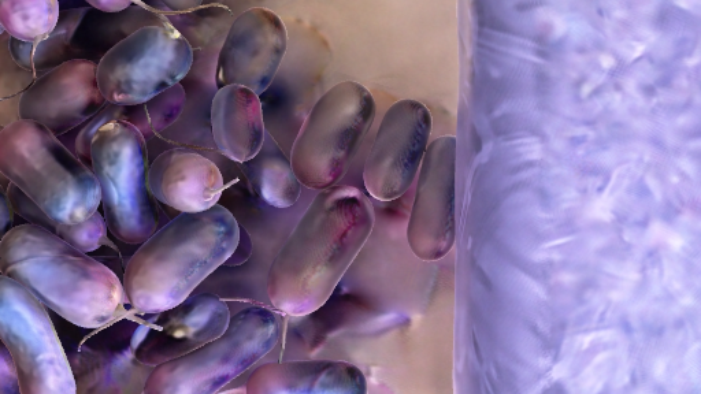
Query: Find the depth of the spot at (115, 287). (in feet)
Result: 7.6 feet
Query: Find the depth of the spot at (103, 234). (in feet)
Result: 7.8 feet
Query: Find the depth of the spot at (546, 381). (in feet)
Result: 6.6 feet
Query: Find the depth of the spot at (267, 62). (in feet)
Result: 7.8 feet
Query: Find the depth of the spot at (438, 203). (in feet)
Result: 7.9 feet
Query: Find the depth of the spot at (679, 286). (in feet)
Result: 6.7 feet
